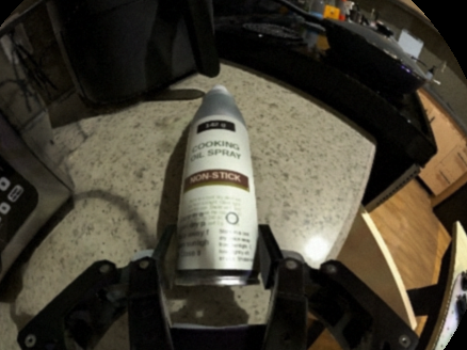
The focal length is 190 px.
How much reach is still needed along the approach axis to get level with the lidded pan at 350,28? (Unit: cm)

Approx. 15.2cm.

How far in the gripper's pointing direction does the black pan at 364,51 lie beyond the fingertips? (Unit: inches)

Approx. 5.5in.

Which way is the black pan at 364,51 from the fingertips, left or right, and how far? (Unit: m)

Right by 0.242m.

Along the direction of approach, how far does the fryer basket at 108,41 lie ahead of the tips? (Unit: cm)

Approx. 9.8cm.

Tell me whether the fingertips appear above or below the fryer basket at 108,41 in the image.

Below.

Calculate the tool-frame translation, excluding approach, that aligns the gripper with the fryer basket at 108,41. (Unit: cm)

Left by 13.5cm, up by 19.5cm.

